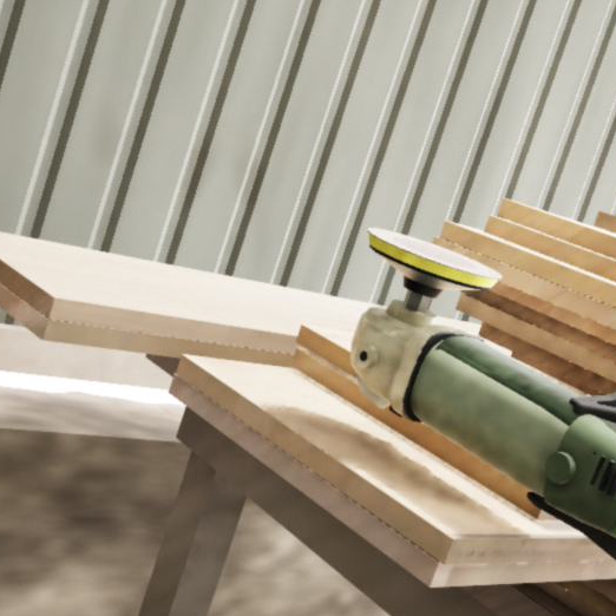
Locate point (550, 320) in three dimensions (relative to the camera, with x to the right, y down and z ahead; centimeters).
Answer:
(22.6, 1.1, 104.5)

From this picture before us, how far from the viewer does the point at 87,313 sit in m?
0.946

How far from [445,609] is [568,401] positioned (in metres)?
0.421

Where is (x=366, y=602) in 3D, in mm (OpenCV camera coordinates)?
(113, 568, 2182)

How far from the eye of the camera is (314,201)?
6.666ft

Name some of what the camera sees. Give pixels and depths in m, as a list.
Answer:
- wooden board (168, 348): 1.008 m
- green sander (539, 439): 0.675 m

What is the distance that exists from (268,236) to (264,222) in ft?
0.095

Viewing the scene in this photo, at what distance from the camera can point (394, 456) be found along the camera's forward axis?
808 millimetres

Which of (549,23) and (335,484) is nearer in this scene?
(335,484)

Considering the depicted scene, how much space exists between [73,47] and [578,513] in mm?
1248

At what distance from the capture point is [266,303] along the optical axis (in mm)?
1216

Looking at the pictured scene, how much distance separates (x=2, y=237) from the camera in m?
1.098

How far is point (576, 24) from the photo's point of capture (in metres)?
2.281

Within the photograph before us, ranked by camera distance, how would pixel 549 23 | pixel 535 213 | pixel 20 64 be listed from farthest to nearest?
pixel 549 23 > pixel 20 64 > pixel 535 213

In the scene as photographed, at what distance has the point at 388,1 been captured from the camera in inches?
78.09

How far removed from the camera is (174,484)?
1.807m

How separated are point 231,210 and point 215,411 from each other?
43.38 inches

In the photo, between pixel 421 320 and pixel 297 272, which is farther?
pixel 297 272
